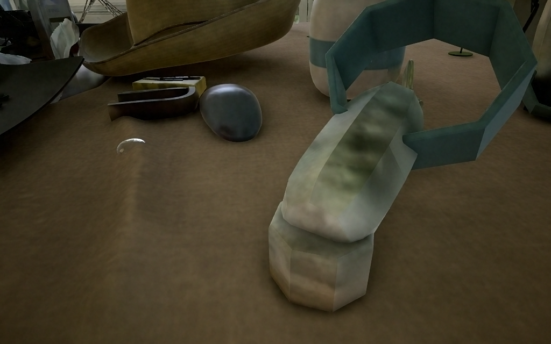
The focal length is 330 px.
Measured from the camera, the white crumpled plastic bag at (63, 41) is 0.366 metres away.
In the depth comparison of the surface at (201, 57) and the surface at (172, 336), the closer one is the surface at (172, 336).
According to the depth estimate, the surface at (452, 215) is 0.149 metres from the camera.
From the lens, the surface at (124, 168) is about 0.188 metres away.
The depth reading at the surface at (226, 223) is 0.147 metres.
